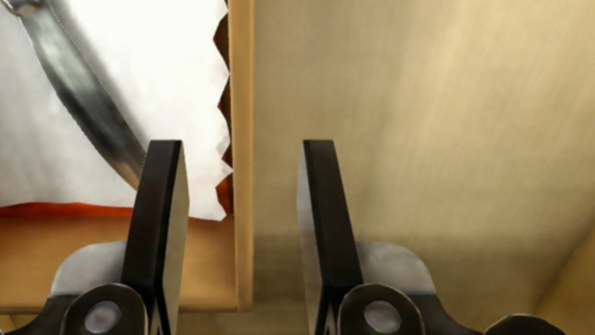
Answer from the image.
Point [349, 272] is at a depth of 8.2 cm.
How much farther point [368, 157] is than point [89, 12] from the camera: 7.7 cm.
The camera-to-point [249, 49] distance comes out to 13.3 cm.
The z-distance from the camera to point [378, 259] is 8.7 cm.
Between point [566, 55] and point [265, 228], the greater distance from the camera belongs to point [265, 228].
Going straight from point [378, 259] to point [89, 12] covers 14.4 cm.
